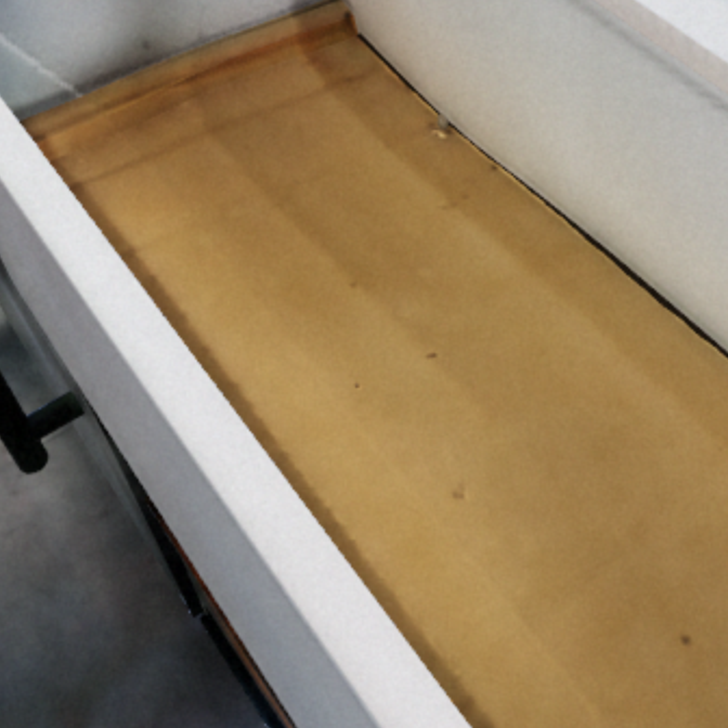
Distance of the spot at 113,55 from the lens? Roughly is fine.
The distance from the camera to the spot at 113,55 comes out to 35 centimetres.

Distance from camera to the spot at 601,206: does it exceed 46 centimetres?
no

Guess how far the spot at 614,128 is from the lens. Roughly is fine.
The spot at 614,128 appears at a camera distance of 29 centimetres.

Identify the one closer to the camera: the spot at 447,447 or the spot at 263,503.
Of the spot at 447,447 and the spot at 263,503, nearest the camera position is the spot at 263,503.

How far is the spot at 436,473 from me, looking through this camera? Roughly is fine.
The spot at 436,473 sits 28 centimetres from the camera.

